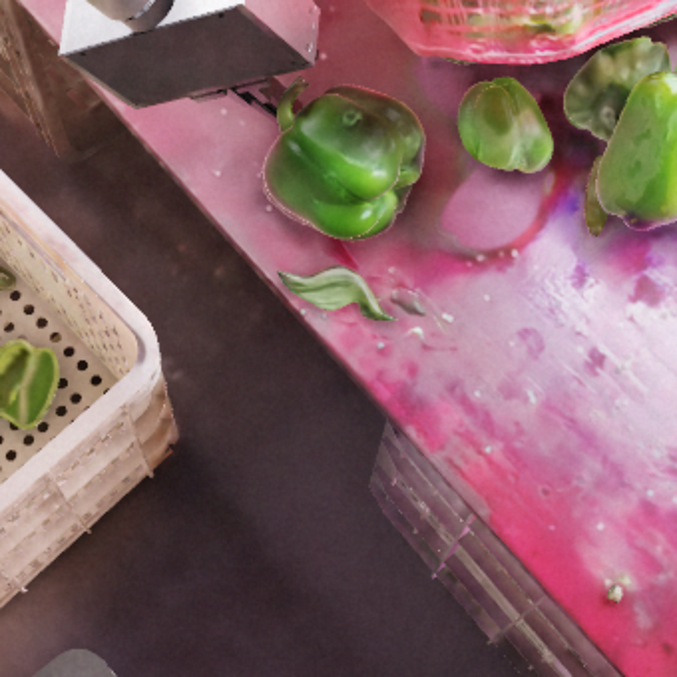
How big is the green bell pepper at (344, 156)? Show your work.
Physical span ≈ 10.4 cm
Edge pixels: (326, 234), (361, 87)
Span in pixels = √((361 − 326)² + (234 − 87)²) = 151 px
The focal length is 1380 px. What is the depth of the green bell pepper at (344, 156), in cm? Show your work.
Depth = focal length × physical span ÷ span in pixels = 1380 × 10.4 ÷ 151 = 95.0 cm
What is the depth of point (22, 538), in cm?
114.0
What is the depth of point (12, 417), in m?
1.33
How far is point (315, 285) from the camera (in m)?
0.99
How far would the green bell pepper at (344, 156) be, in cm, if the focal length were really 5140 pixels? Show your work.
Depth = focal length × physical span ÷ span in pixels = 5140 × 10.4 ÷ 151 = 354.0 cm
